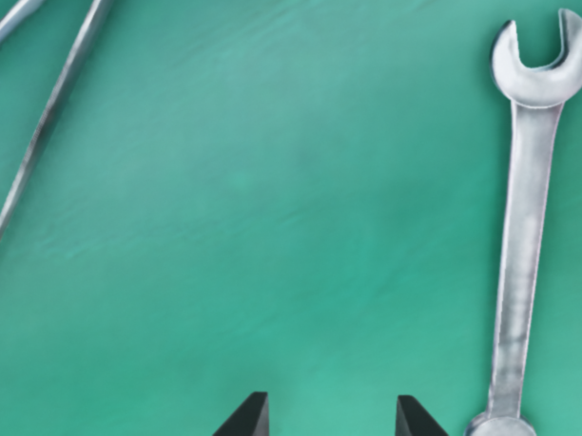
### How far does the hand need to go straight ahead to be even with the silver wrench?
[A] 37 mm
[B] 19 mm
[A]

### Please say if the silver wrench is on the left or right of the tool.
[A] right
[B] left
[A]

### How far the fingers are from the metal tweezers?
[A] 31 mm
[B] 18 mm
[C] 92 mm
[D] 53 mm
[C]

